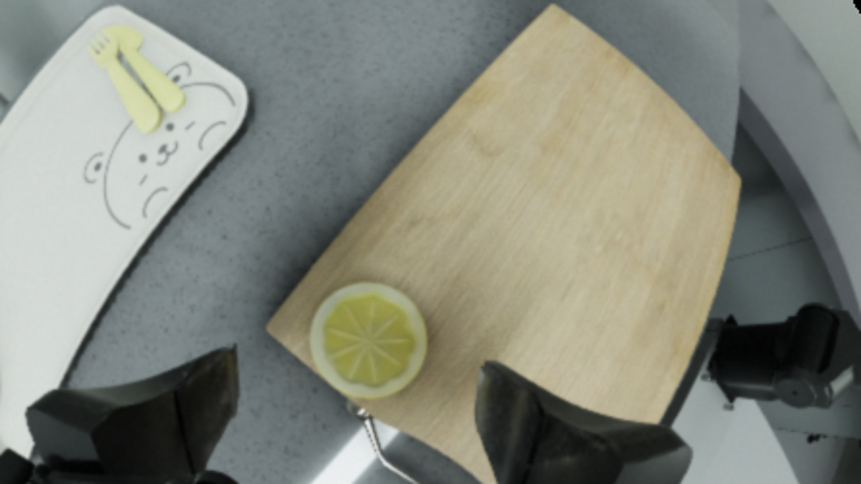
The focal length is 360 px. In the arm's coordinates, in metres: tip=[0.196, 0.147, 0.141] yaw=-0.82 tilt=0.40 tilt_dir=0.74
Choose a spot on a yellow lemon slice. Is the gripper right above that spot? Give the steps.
Yellow lemon slice: at (365, 321)
Spot straight below the gripper: (362, 361)
Gap right in the image ~ 0.001 m
Gap up in the image ~ 0.020 m
Image right, in the arm's axes = (cos(yaw), sin(yaw)) = (cos(-0.82), sin(-0.82)) = (0.682, -0.731)
Image up, in the arm's axes = (-sin(yaw), cos(yaw)) = (0.731, 0.682)
Move = gap right * image right + gap up * image up = 0.001 * (0.682, -0.731) + 0.020 * (0.731, 0.682) = (0.015, 0.013) m
New position = tip + move = (0.196, 0.147) + (0.015, 0.013) = (0.211, 0.160) m
Distance to move = sqrt(0.015**2 + 0.013**2) = 0.01985 m
Lined up (within 0.02 m)? 0.01985 < 0.02, so yes
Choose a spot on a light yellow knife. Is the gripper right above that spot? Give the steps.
Light yellow knife: at (161, 85)
Spot straight below the gripper: (362, 361)
Gap right in the image ~ -0.159 m
Gap up in the image ~ 0.169 m
Image right, in the arm's axes = (cos(yaw), sin(yaw)) = (cos(-0.82), sin(-0.82)) = (0.682, -0.731)
Image up, in the arm's axes = (-sin(yaw), cos(yaw)) = (0.731, 0.682)
Move = gap right * image right + gap up * image up = -0.159 * (0.682, -0.731) + 0.169 * (0.731, 0.682) = (0.015, 0.231) m
New position = tip + move = (0.196, 0.147) + (0.015, 0.231) = (0.211, 0.378) m
Distance to move = sqrt(0.015**2 + 0.231**2) = 0.231 m
Lined up (within 0.02 m)? 0.231 >= 0.02, so no
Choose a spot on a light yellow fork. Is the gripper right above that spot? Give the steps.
Light yellow fork: at (139, 103)
Spot straight below the gripper: (362, 361)
Gap right in the image ~ -0.171 m
Gap up in the image ~ 0.153 m
Image right, in the arm's axes = (cos(yaw), sin(yaw)) = (cos(-0.82), sin(-0.82)) = (0.682, -0.731)
Image up, in the arm's axes = (-sin(yaw), cos(yaw)) = (0.731, 0.682)
Move = gap right * image right + gap up * image up = -0.171 * (0.682, -0.731) + 0.153 * (0.731, 0.682) = (-0.005, 0.229) m
New position = tip + move = (0.196, 0.147) + (-0.005, 0.229) = (0.191, 0.376) m
Distance to move = sqrt((-0.005)**2 + 0.229**2) = 0.229 m
Lined up (within 0.02 m)? 0.229 >= 0.02, so no
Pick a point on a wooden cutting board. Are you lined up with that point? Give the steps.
Wooden cutting board: at (583, 193)
Spot straight below the gripper: (362, 361)
Gap right in the image ~ 0.127 m
Gap up in the image ~ 0.098 m
Image right, in the arm's axes = (cos(yaw), sin(yaw)) = (cos(-0.82), sin(-0.82)) = (0.682, -0.731)
Image up, in the arm's axes = (-sin(yaw), cos(yaw)) = (0.731, 0.682)
Move = gap right * image right + gap up * image up = 0.127 * (0.682, -0.731) + 0.098 * (0.731, 0.682) = (0.158, -0.026) m
New position = tip + move = (0.196, 0.147) + (0.158, -0.026) = (0.354, 0.121) m
Distance to move = sqrt(0.158**2 + (-0.026)**2) = 0.160 m
Lined up (within 0.02 m)? 0.160 >= 0.02, so no
